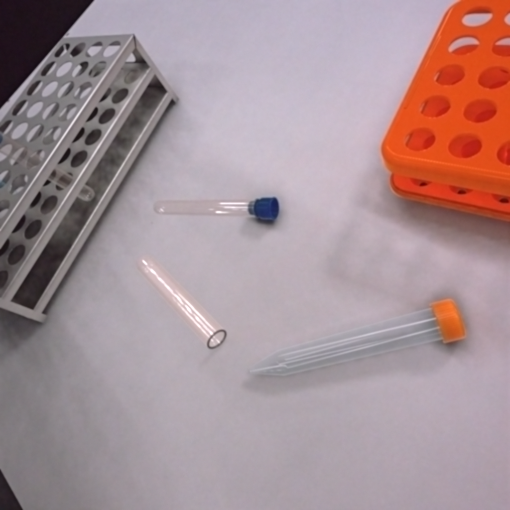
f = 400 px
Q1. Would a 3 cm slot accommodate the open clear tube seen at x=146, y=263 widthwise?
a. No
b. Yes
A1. b

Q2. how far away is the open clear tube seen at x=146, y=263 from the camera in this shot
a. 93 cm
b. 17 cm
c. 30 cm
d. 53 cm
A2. c

